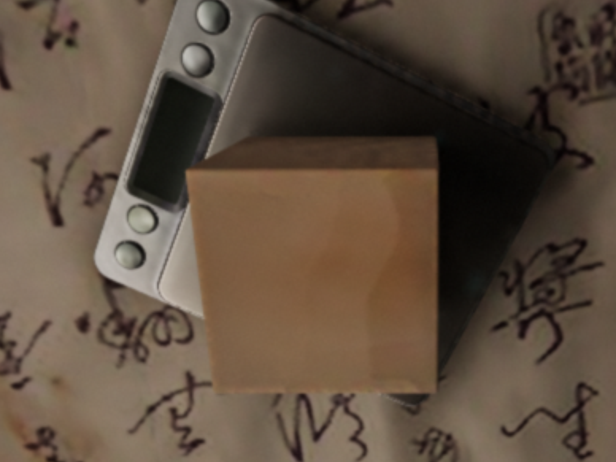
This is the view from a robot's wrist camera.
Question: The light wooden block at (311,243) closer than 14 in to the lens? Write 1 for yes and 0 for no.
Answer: 1

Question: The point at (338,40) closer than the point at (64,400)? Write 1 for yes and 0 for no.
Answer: 1

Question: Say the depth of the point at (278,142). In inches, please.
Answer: 8.5 in

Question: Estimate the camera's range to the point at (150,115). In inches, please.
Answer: 9.4 in

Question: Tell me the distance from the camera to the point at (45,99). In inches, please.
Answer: 10.0 in

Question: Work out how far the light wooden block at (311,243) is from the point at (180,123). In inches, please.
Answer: 3.3 in

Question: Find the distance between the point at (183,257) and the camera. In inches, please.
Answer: 9.7 in

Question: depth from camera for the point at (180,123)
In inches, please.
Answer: 9.4 in

